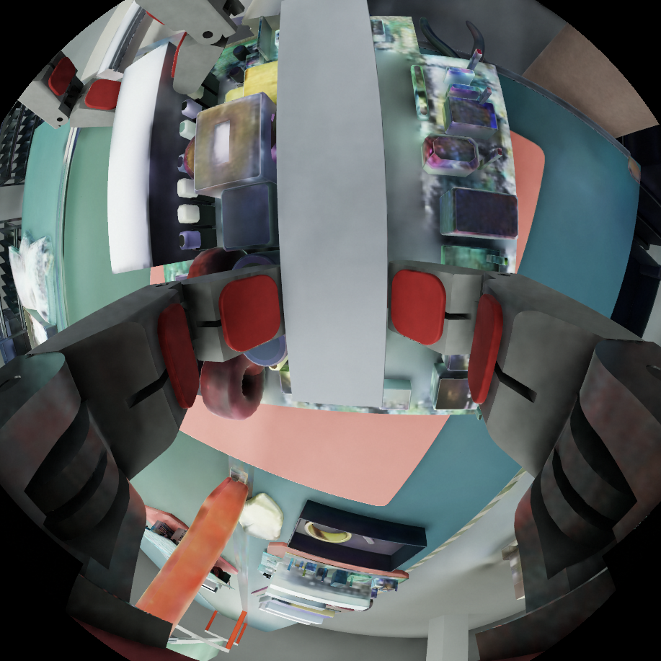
Which is at less depth: the white plastic bag near column 30, row 290 or the surface at column 342, row 169?
the surface at column 342, row 169

Which is at less depth: the orange strip near column 211, row 514 or the surface at column 270, row 400?
the surface at column 270, row 400

Which is at less depth: the surface at column 169, row 430 or the black tray near column 386, row 538?
the surface at column 169, row 430

Which is at less depth: the surface at column 182, row 344 or the surface at column 274, row 189?
the surface at column 182, row 344

Which is at less depth: the surface at column 475, row 418 or the surface at column 312, row 488?
the surface at column 475, row 418

For the log: distance between the black tray near column 386, row 538 and the surface at column 312, row 488 (centimeters)? A rough figure will do.
about 14 centimetres

